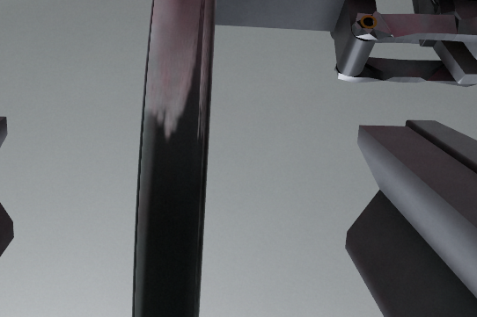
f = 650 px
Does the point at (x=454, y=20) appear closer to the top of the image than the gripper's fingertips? yes
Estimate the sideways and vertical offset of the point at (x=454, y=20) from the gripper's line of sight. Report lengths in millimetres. 96 millimeters to the right / 18 millimeters up
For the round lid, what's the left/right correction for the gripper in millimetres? 3 millimeters to the left
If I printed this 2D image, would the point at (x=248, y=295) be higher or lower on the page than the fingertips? lower
